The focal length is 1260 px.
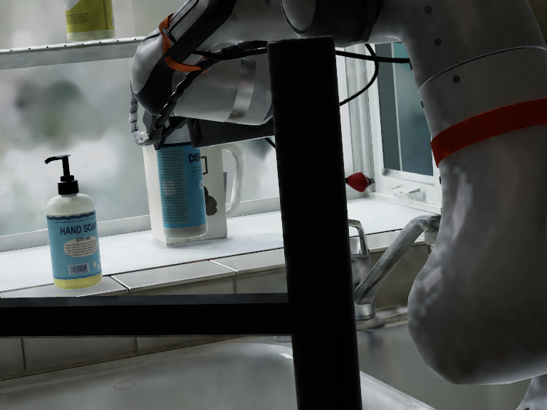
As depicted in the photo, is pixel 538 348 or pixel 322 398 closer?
pixel 322 398

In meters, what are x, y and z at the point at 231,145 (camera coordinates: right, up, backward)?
(-0.067, 0.095, -2.027)

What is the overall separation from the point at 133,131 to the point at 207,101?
0.152m

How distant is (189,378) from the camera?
1701 millimetres

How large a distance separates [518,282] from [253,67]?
0.605 meters

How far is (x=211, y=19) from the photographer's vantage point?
1.305 metres

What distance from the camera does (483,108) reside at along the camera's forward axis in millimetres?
983

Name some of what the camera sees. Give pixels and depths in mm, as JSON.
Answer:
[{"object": "blue soap pump bottle", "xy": [63, 227], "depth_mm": 1705}, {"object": "wire shelf", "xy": [30, 60], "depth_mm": 1808}]

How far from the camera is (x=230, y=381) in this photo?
170.8 cm

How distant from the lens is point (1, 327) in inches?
28.12

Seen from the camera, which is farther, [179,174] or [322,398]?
[179,174]

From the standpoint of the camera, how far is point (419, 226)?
1.535 metres

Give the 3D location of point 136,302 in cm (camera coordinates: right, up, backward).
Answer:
(-7.5, -5.3, -69.4)

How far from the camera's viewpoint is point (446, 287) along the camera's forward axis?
0.929 meters

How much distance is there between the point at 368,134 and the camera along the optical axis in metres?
2.283

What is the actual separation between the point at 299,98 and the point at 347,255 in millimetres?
87

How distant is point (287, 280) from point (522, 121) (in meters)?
0.376

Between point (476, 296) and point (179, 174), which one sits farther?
point (179, 174)
